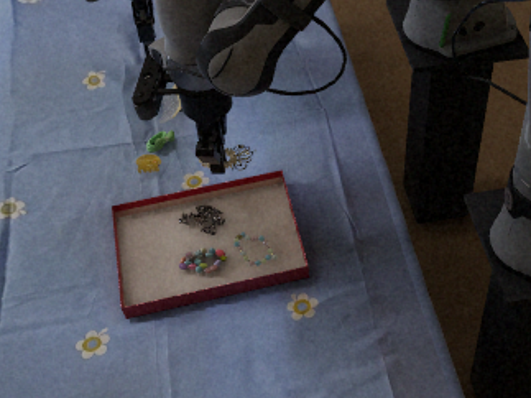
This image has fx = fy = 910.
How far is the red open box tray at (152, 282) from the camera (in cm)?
141.9
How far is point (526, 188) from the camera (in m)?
1.307
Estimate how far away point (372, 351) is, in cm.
129.8
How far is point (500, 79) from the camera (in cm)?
254.2
